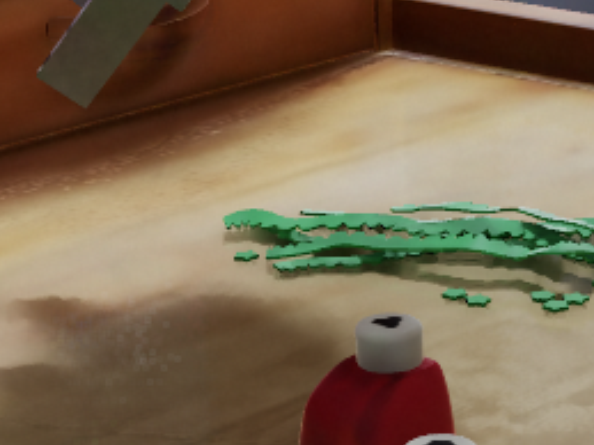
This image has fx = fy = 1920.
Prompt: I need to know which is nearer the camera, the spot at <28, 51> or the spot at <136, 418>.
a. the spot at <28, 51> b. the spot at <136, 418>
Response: b. the spot at <136, 418>

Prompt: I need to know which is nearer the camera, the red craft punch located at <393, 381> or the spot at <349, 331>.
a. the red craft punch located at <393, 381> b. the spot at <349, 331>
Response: a. the red craft punch located at <393, 381>

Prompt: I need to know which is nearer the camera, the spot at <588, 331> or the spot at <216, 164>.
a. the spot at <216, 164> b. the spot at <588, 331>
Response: b. the spot at <588, 331>

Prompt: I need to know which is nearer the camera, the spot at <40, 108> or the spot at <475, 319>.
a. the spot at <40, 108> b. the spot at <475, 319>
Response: b. the spot at <475, 319>

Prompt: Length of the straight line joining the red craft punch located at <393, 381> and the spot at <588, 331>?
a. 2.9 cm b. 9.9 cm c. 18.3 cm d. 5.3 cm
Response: b. 9.9 cm

